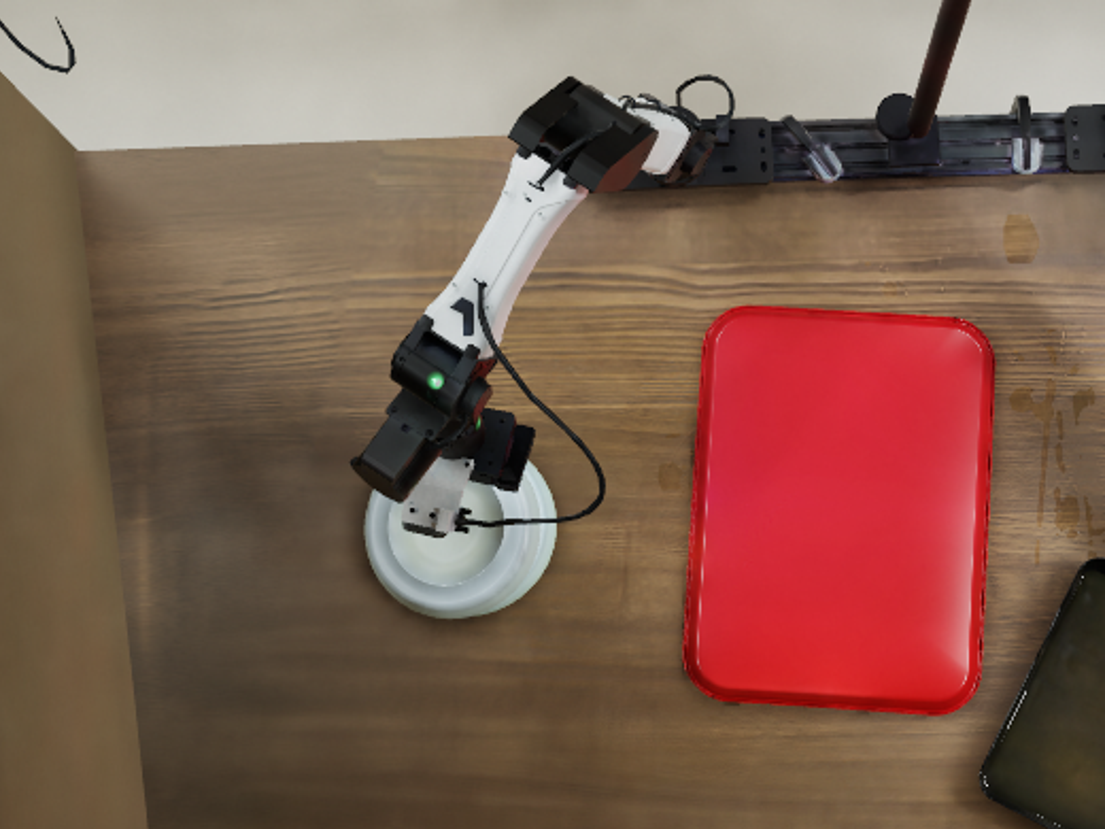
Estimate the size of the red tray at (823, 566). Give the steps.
True size ≈ 40.5 cm
Edge pixels: (829, 707), (853, 310)
Size in the image = √((853 - 829)² + (707 - 310)²) = 398 px
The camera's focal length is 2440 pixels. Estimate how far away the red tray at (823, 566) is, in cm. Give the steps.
Depth = focal length · true size / size in the image = 2440 · 40.5 / 398 = 248.3 cm
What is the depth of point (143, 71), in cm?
334.1
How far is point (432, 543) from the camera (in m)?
2.440
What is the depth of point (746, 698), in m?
2.442
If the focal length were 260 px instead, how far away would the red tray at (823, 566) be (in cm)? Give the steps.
Depth = focal length · true size / size in the image = 260 · 40.5 / 398 = 26.5 cm
